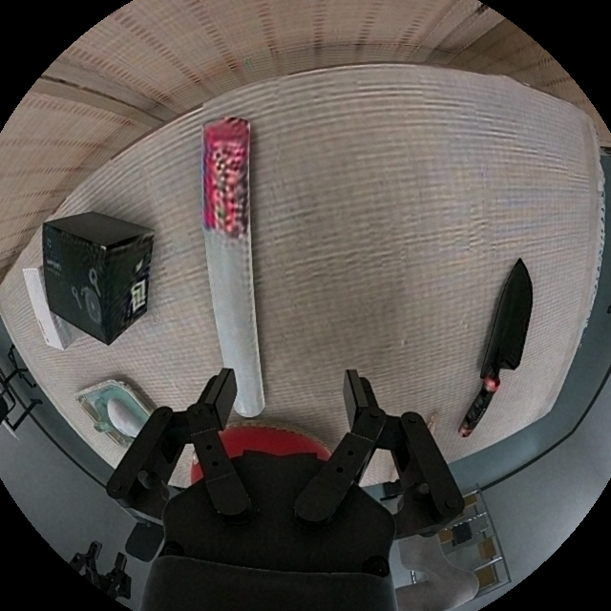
Q: delta depth the white computer mouse seen at <129, 419> vs the black box seen at <108, 250>? Answer in centimeters. Number only.
A: 17.4
Q: Give the range difference of the surface at <37, 316> relative to the surface at <425, 460>. Answer in centimeters. Number only.
A: 11.3
Q: How far is the surface at <165, 451> from where the picture was taken? Answer in centimeters. Number only.
A: 9.6
Q: How far into the scene is the surface at <109, 237>, counting from the camera? Answer in centimeters. Number only.
A: 15.6
